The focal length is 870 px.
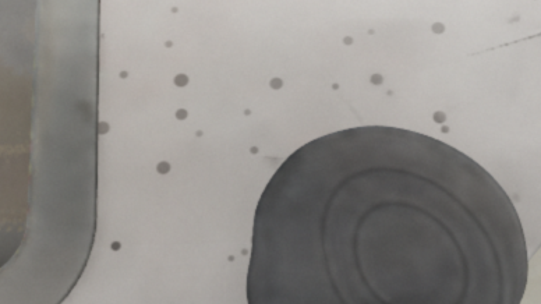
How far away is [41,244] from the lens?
0.637ft

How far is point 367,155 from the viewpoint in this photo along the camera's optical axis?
0.135m

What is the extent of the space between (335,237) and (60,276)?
0.084 m

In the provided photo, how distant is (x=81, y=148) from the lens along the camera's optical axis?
0.666 feet

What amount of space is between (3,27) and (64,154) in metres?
0.107

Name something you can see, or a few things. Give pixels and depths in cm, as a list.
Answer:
- dark gray cylinder (370, 211): 13.2 cm

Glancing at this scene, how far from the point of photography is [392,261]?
13.0 centimetres

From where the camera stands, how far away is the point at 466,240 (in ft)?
0.428

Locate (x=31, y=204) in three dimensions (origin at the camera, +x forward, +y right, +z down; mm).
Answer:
(198, -54, 12)

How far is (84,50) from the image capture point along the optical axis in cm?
21.2

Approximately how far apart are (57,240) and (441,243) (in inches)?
3.84

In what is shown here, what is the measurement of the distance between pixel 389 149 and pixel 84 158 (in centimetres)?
9.1

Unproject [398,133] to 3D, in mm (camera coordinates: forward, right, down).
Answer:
(135, 20, -3)

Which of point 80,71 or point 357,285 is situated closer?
point 357,285

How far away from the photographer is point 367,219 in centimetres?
13.2

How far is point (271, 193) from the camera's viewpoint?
0.135 metres
